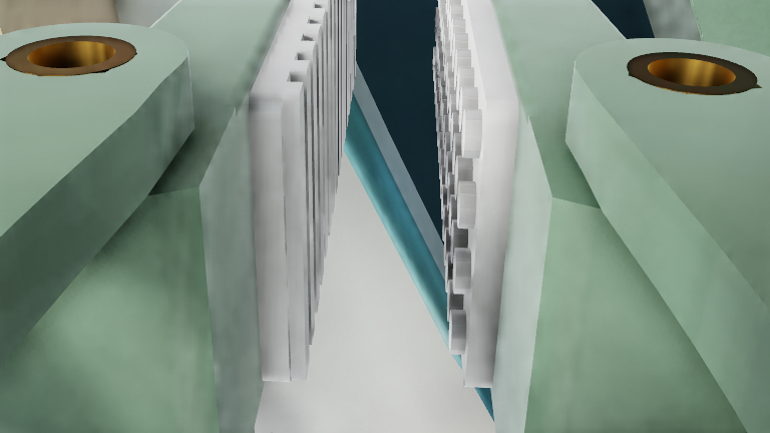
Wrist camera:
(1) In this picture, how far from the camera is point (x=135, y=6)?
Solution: 0.289 m.
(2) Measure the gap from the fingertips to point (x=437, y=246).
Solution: 0.236 m.
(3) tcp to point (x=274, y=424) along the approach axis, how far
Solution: 0.168 m.
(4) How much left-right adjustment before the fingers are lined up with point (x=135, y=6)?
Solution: 0.084 m left.
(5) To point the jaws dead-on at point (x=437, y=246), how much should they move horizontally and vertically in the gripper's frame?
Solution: 0.014 m right, 0.144 m down.
